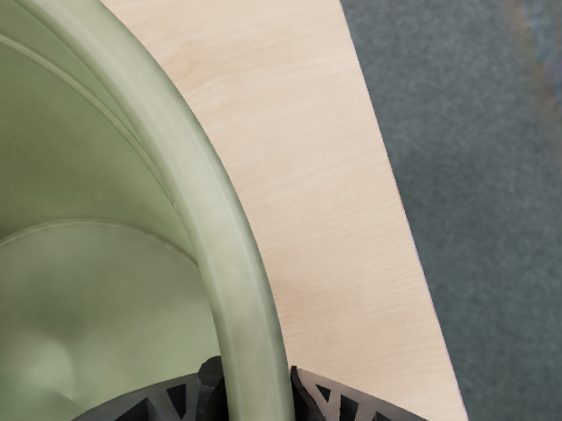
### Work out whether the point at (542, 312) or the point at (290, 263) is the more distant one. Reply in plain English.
Of the point at (542, 312) and the point at (290, 263), the camera is farther from the point at (542, 312).

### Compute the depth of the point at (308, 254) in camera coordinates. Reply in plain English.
The distance between the lens and the point at (308, 254) is 32.0 cm.

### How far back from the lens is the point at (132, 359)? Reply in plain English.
The range from the camera to the point at (132, 359) is 28.9 cm.

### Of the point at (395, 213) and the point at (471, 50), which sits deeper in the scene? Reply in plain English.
Of the point at (395, 213) and the point at (471, 50), the more remote from the camera is the point at (471, 50).

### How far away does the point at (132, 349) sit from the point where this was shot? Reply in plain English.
The point at (132, 349) lies at roughly 29.0 cm from the camera.

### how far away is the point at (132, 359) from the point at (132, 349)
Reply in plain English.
The segment joining the point at (132, 349) and the point at (132, 359) has a length of 0.5 cm.

